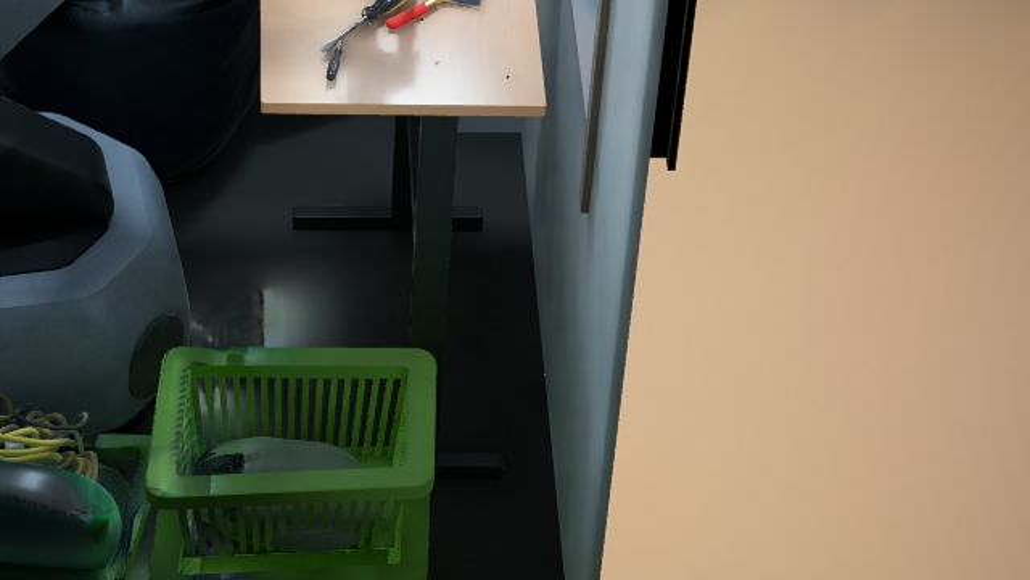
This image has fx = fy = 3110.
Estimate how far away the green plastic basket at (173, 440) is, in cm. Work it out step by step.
Physical size ≈ 38.3 cm
Edges: (148, 463), (434, 463)
Size in the image = 434 - 148 = 286 px
Distance from the camera = focal length × physical size / size in the image = 3110 × 38.3 / 286 = 416.5 cm
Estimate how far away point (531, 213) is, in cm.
508.8
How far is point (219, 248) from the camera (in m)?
5.03
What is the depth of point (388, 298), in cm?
496.8
